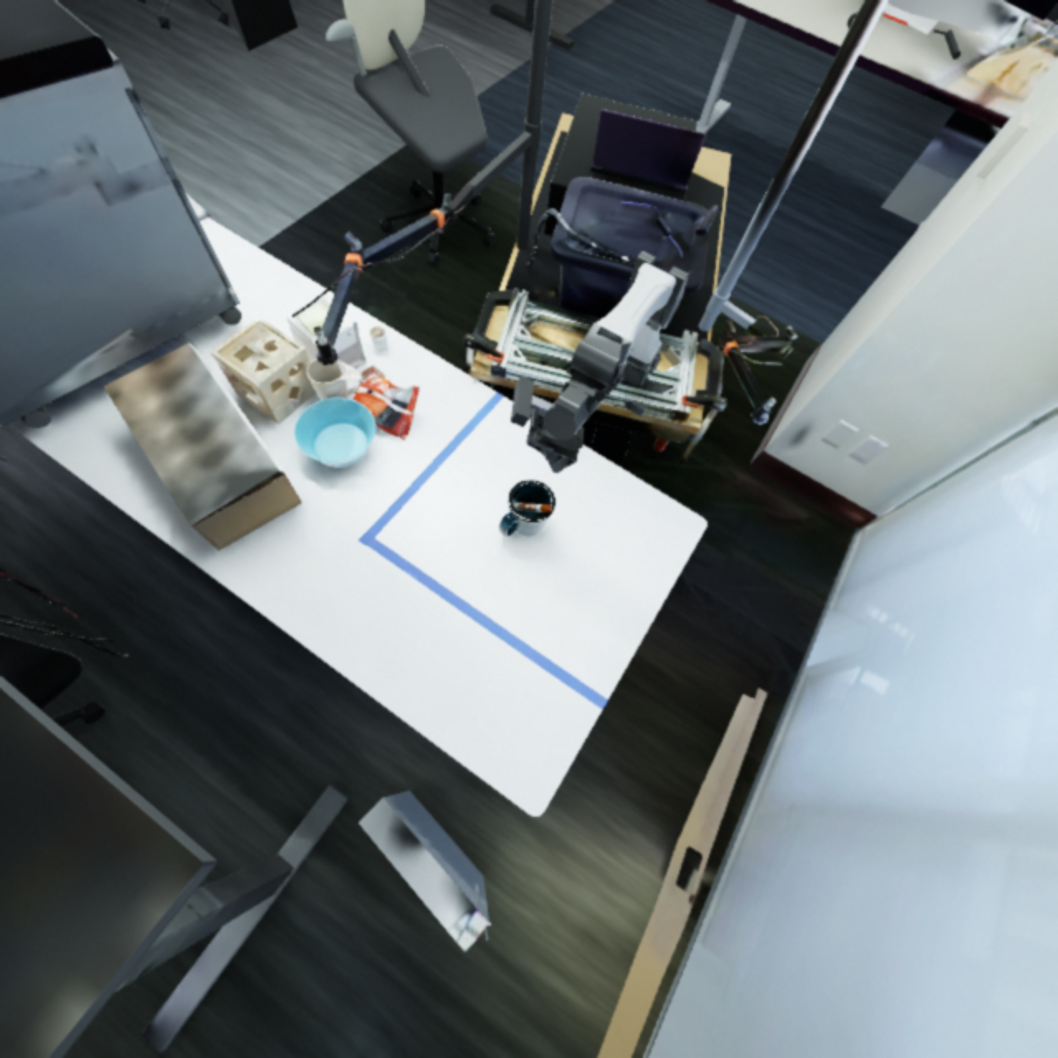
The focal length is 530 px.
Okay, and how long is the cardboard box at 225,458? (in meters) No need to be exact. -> 0.4 m
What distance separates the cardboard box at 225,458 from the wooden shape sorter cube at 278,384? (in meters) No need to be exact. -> 0.3 m
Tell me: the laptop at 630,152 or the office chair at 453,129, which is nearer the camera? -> the laptop
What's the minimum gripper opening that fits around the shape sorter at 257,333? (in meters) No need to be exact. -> 0.1 m
